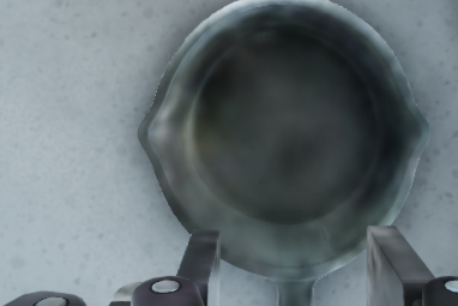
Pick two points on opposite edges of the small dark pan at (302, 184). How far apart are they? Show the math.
Actual span ≈ 9.5 cm
Edge pixels: (179, 46), (392, 221)
Span in pixels = sqrt((392 - 179)^2 + (221 - 46)^2) = 276 px
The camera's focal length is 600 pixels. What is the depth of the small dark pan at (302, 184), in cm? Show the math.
Depth = focal length * actual span / span in pixels = 600 * 9.5 / 276 = 20.7 cm
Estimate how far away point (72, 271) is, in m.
0.231
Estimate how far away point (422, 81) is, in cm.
23.2
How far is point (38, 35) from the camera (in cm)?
23.3
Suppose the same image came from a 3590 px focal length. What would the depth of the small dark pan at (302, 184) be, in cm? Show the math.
Depth = focal length * actual span / span in pixels = 3590 * 9.5 / 276 = 123.6 cm
